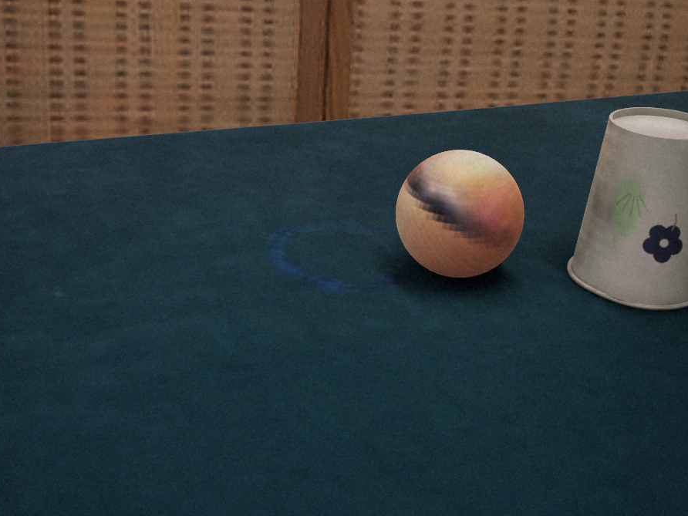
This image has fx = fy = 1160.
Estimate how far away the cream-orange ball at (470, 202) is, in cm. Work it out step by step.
Real span ~ 6.3 cm
Opposite edges: (414, 259), (505, 168)
Span in pixels = sqrt((505 - 414)**2 + (259 - 168)**2) = 129 px
Distance from the camera = focal length * real span / span in pixels = 1160 * 6.3 / 129 = 56.7 cm
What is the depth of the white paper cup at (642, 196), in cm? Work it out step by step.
Real span ~ 10.4 cm
Opposite edges: (634, 307), (650, 107)
Span in pixels = sqrt((650 - 634)**2 + (307 - 107)**2) = 201 px
Distance from the camera = focal length * real span / span in pixels = 1160 * 10.4 / 201 = 60.0 cm
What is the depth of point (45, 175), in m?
0.694
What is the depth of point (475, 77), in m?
1.174
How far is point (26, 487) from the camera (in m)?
0.409
